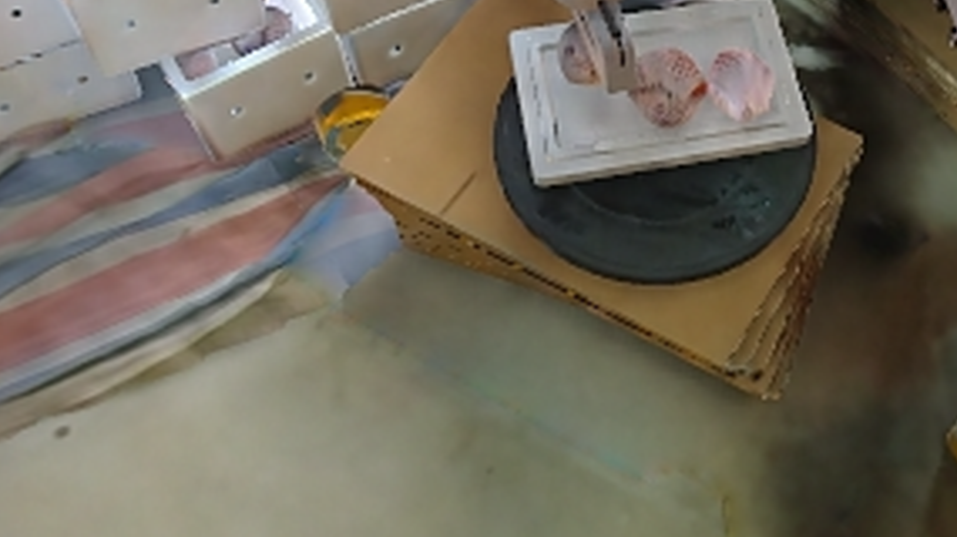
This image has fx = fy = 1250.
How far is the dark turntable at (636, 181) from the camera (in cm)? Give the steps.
Real span: about 36.4 cm
Edge pixels: (501, 181), (811, 181)
Span in the image = 811 - 501 = 310 px
Depth = focal length * real span / span in the image = 1250 * 36.4 / 310 = 146.8 cm
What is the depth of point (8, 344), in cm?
156.4
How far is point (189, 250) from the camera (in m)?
1.628
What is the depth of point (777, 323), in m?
1.439
